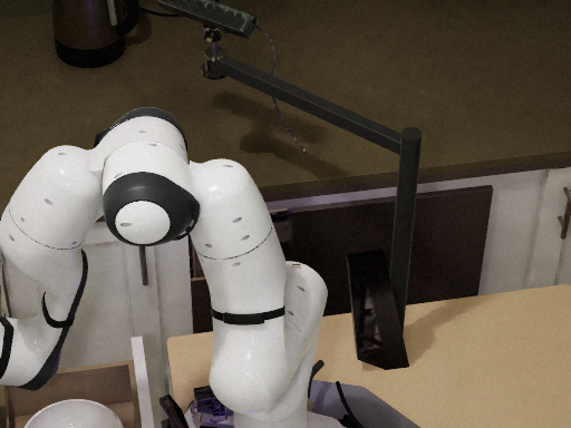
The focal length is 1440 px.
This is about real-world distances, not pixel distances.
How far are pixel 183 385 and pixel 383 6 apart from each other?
997 millimetres

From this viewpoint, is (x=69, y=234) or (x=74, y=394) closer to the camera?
(x=69, y=234)

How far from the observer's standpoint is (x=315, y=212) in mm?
2719

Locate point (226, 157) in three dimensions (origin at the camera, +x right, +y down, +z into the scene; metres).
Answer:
(-0.109, -0.105, 2.685)

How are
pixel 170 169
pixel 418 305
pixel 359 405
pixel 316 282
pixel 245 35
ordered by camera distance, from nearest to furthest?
pixel 170 169 → pixel 316 282 → pixel 245 35 → pixel 359 405 → pixel 418 305

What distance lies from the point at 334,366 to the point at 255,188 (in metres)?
0.70

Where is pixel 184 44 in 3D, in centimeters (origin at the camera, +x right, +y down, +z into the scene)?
(-20.5, -34.6, 293.5)

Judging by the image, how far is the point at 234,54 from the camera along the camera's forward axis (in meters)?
2.91

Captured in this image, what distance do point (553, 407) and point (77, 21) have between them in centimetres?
116.5

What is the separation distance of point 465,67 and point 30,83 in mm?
864

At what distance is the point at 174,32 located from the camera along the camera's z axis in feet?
9.72

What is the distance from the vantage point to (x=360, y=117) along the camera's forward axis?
2.26 metres

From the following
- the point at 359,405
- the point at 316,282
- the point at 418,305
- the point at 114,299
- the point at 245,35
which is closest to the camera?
the point at 316,282

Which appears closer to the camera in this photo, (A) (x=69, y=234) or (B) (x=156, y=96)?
(A) (x=69, y=234)

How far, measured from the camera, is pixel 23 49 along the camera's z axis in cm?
291.8

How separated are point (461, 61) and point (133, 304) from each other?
81.4 centimetres

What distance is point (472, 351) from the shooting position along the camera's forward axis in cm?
253.2

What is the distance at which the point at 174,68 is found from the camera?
2877mm

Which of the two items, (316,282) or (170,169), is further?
(316,282)

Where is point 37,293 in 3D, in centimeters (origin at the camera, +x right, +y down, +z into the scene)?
(-47.0, 15.1, 273.2)

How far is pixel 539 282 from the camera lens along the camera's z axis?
2.96 m

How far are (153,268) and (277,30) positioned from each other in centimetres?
58.2

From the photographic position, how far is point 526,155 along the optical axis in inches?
106.12
